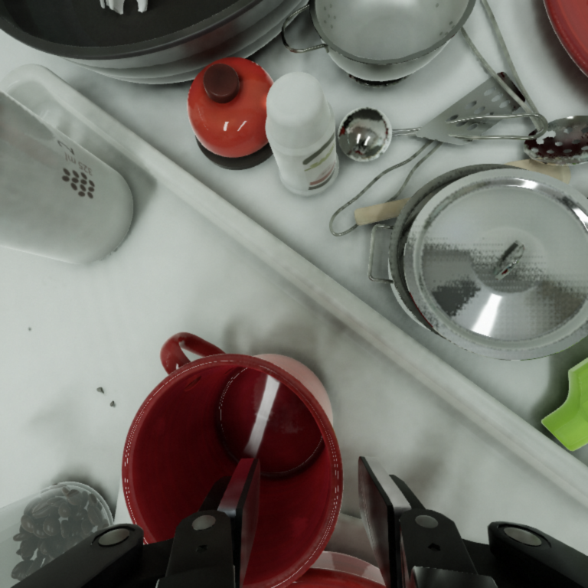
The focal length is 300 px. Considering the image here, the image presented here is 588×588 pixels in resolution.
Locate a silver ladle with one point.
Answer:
[354,139]

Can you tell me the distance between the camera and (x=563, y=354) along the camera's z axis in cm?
18.1

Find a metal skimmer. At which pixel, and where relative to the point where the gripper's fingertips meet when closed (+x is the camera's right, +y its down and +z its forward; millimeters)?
[557,125], offset (165, -179, 82)

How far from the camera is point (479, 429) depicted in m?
0.176

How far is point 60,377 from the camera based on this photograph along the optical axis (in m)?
0.226

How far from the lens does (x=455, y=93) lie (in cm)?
21.0

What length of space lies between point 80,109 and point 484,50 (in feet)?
0.949

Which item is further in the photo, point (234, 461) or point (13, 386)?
point (13, 386)

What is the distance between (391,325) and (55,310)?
0.247 metres

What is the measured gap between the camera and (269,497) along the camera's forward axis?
0.563 feet

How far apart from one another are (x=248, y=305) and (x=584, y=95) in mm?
260

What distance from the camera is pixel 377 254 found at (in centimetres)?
20.5

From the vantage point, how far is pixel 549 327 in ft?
0.488

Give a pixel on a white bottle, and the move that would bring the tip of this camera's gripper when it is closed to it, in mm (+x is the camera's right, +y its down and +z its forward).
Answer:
(289, 113), offset (-8, -159, 36)

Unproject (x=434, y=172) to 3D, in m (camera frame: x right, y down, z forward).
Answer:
(0.095, -0.082, 0.206)

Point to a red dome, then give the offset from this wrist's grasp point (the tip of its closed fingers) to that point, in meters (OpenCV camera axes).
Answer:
[228,125], offset (-0.048, -0.179, 0.082)

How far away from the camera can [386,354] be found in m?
0.186

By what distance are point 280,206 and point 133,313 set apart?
0.438ft

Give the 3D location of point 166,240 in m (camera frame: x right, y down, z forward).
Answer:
(-0.095, -0.040, 0.225)

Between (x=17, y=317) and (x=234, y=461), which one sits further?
(x=17, y=317)

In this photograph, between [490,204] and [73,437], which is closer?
[490,204]
